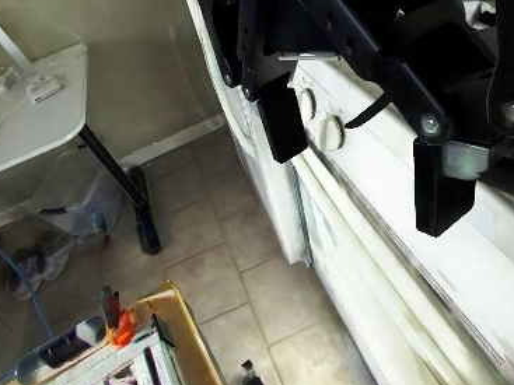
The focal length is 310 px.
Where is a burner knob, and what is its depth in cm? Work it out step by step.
Location: (325, 136)
Edges: (330, 114), (330, 150)
Apparent size = 150 − 114 = 36 px
Actual size ≈ 5.3 cm
Depth = focal length × actual size / apparent size = 310 × 5.3 / 36 = 45.6 cm
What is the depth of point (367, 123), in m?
0.382
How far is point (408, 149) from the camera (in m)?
0.325
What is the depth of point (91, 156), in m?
1.661
